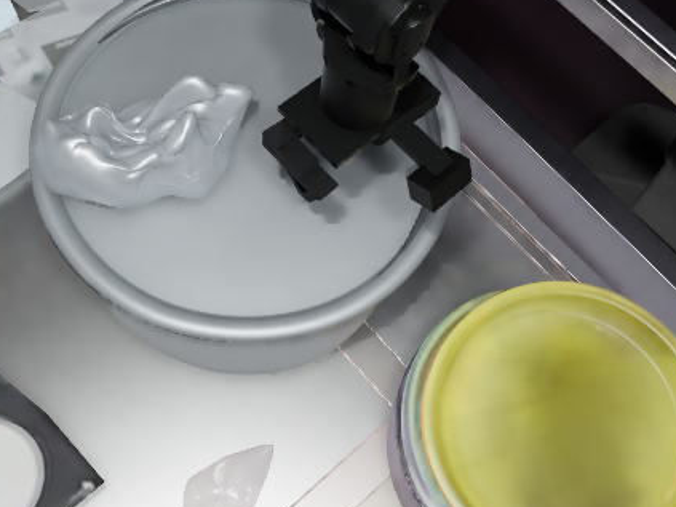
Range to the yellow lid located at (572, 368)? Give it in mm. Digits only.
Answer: 862
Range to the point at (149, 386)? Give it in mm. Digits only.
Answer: 951
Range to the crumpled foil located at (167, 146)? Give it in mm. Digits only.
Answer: 784
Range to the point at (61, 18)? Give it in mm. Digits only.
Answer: 1101
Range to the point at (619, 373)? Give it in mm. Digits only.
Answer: 862
